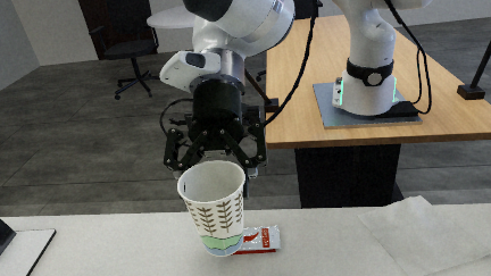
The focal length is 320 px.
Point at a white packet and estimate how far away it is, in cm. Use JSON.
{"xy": [258, 240], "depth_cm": 49.9}
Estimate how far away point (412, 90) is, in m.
1.066
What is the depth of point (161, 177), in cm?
216.9
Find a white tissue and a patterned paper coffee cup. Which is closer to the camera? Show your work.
White tissue: pixel (438, 236), depth ≈ 47.1 cm
Patterned paper coffee cup: pixel (225, 233), depth ≈ 42.4 cm
Depths: 42.4 < 47.1
Answer: patterned paper coffee cup
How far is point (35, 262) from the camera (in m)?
0.529
